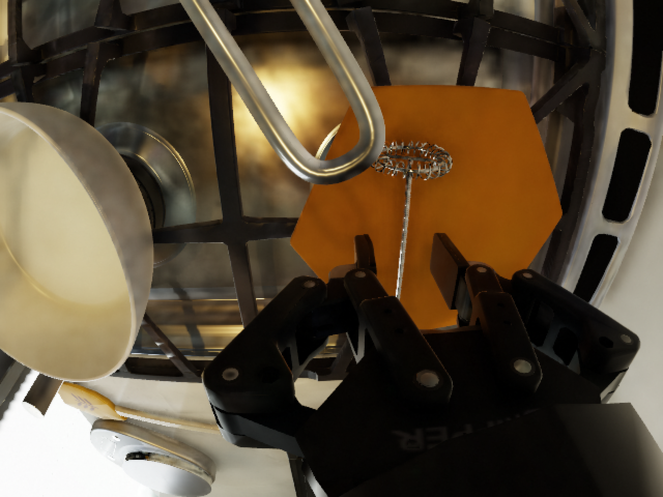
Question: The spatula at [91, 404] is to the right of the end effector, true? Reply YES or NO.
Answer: NO.

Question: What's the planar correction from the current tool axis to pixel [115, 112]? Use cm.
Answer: It's 21.2 centimeters to the left and 8.1 centimeters up.

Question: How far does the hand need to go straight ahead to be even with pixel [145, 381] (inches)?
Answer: Still 3.2 inches.

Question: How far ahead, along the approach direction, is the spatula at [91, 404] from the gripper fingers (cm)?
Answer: Around 6.5 centimeters to go.

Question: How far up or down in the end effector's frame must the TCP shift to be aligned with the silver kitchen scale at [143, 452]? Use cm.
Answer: You'd move 33.2 centimeters down.

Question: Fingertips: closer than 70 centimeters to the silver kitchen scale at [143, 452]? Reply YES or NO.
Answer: YES.

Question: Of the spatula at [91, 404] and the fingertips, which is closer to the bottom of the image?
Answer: The spatula at [91, 404] is closer to the bottom edge than the fingertips.

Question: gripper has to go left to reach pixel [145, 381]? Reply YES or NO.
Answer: YES.

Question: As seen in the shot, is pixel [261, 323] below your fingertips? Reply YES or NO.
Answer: YES.

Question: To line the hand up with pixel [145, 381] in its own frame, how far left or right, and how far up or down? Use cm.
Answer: To line the gripper up with pixel [145, 381] in its own frame, it should move 24.7 centimeters to the left and 20.2 centimeters down.

